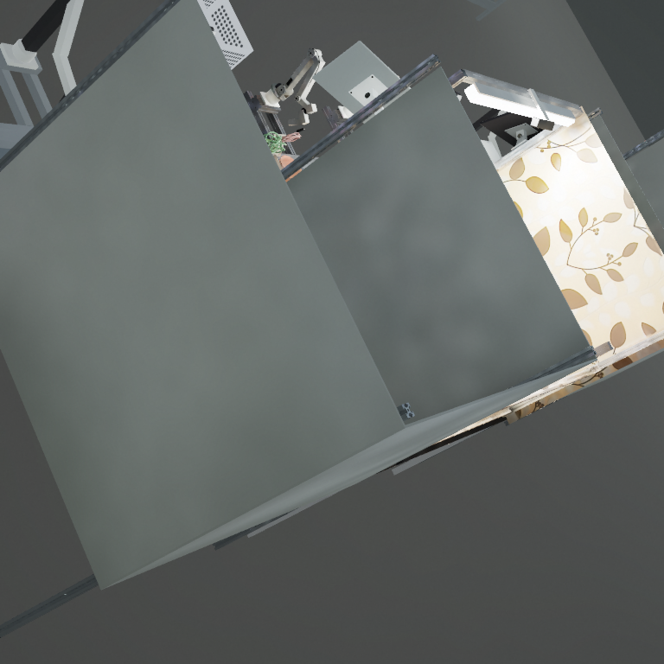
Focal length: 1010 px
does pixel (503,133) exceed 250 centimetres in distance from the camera yes
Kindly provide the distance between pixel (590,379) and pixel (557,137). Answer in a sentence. As the crow flies, pixel (590,379) to pixel (557,137) is 109 centimetres.
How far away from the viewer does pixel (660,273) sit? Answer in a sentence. The estimated depth of pixel (660,273) from the camera is 432 centimetres.
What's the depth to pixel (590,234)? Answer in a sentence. Pixel (590,234) is at a depth of 447 centimetres.
